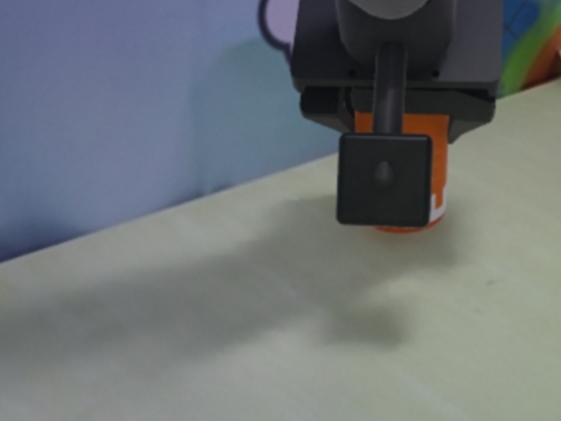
Which is further off, the surface at (341, 151) or the surface at (318, 95)?
Answer: The surface at (318, 95).
At what distance from the camera does the surface at (385, 84) appear?
Answer: 416 millimeters.
the depth at the surface at (355, 202)?
Answer: 409 millimeters.
what is distance of the surface at (331, 45) to the camera
Answer: 456 millimeters.
What's the distance from my viewpoint to the surface at (357, 26)?
Answer: 422 millimeters.
Check: the surface at (381, 28) nearer than 180 millimeters to camera?
Answer: No.
